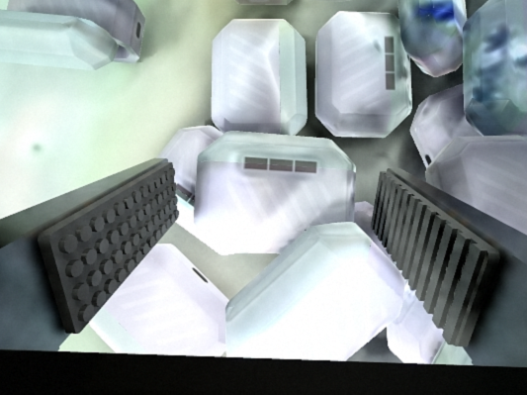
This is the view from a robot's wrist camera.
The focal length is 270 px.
Q1. Going 0.02m along the direction the fingers point: short of the case at pixel 359,73 still?
A1. yes

Q2. Is the point at 404,108 at a distance of less than 0.1m from the tips of the gripper fingers?
A2. yes

Q3. The case at pixel 359,73 sits on which side of the fingers, left or right? Use a full sentence.
A3. With the gripper as reference, the case at pixel 359,73 sits to the right.

